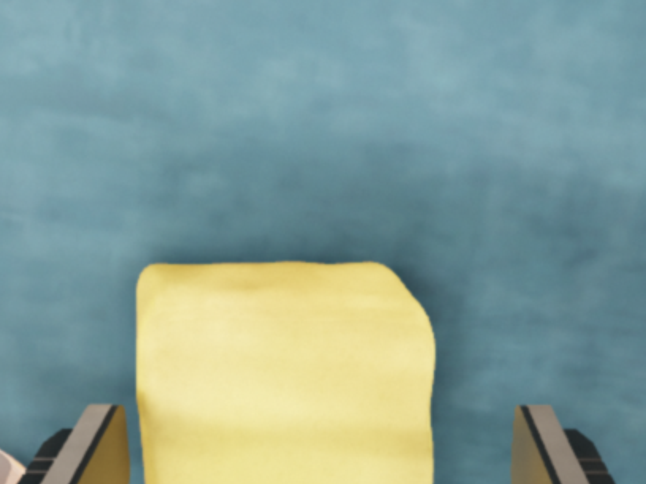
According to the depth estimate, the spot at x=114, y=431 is 16.3 cm from the camera.
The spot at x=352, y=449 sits 18.0 cm from the camera.
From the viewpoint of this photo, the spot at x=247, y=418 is 17.6 cm away.
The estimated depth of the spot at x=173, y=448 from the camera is 17.7 cm.
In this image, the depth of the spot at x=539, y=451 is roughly 14.7 cm.
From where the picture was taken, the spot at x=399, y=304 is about 17.5 cm away.
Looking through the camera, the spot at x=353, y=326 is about 17.2 cm away.
